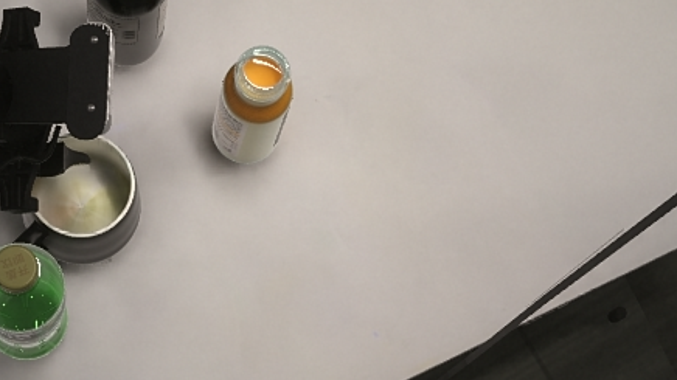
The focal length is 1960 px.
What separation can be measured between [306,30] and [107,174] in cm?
20.5

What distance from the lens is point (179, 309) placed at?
155.5 centimetres

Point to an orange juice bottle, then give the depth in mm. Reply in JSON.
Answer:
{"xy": [255, 86], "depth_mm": 1410}

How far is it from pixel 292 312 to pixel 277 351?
3.4cm

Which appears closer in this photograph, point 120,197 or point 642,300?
point 120,197

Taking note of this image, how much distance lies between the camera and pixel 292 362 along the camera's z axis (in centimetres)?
155.7

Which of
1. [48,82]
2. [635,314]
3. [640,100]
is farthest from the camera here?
[635,314]

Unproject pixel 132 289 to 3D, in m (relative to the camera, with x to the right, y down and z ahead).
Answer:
(-0.163, 0.079, 1.554)

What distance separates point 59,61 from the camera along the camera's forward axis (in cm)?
132.6

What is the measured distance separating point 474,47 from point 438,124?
0.244 feet

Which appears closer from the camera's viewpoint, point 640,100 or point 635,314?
point 640,100

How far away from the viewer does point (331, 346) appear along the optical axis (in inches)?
61.53

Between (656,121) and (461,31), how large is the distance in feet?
0.587

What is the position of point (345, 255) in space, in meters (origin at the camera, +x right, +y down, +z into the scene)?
(0.006, 0.053, 1.581)

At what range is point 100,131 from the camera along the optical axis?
4.328 ft

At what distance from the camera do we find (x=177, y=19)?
5.274 feet

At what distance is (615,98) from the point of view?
5.372 feet

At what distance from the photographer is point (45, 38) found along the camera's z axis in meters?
1.591

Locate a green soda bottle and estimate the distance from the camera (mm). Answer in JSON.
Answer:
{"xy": [38, 314], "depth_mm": 1357}
